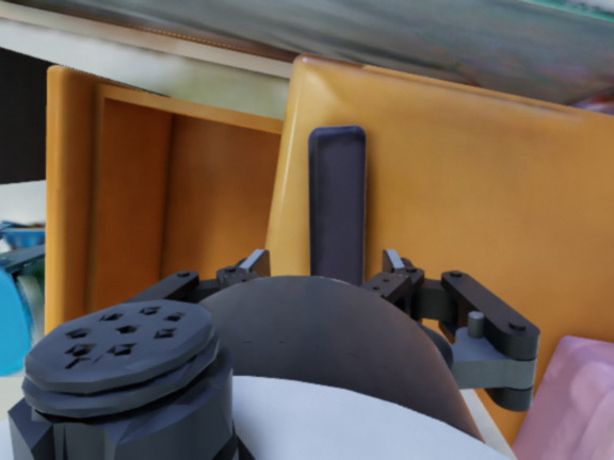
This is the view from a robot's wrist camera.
Measured from the camera, the closer of the dark glasses case at <340, 194> and the spot at pixel <174, 378> is the spot at pixel <174, 378>.
The spot at pixel <556, 49> sits 0.260 m from the camera.
The nearer to the camera, of the spot at pixel <469, 23> and the spot at pixel <207, 51>, is the spot at pixel <469, 23>.
The dark glasses case at <340, 194> lies at a distance from the spot at pixel <560, 257> of about 0.169 m.
The scene depth at the spot at pixel <581, 63> is 0.271 m.
The actual distance between the spot at pixel <174, 378> and the spot at pixel <581, 63> is close to 0.370 m.
